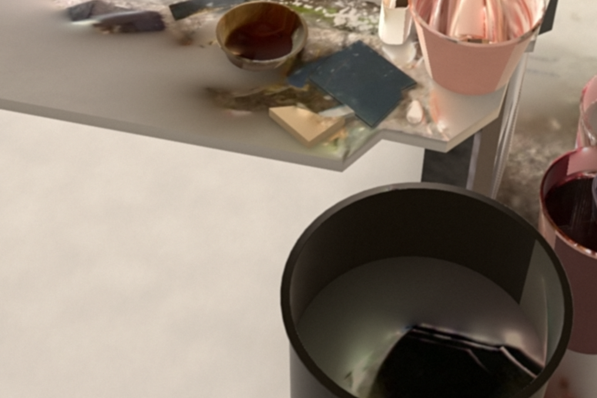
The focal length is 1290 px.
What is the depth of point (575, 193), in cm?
275.6
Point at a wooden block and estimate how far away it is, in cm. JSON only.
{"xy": [309, 127], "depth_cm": 230.4}
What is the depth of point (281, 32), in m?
2.488
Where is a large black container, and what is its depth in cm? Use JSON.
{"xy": [388, 289], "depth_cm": 243.4}
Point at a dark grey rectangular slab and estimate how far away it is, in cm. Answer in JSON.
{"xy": [191, 6], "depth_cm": 254.0}
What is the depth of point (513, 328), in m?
2.387
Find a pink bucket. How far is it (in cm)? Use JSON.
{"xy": [442, 0], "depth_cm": 247.4}
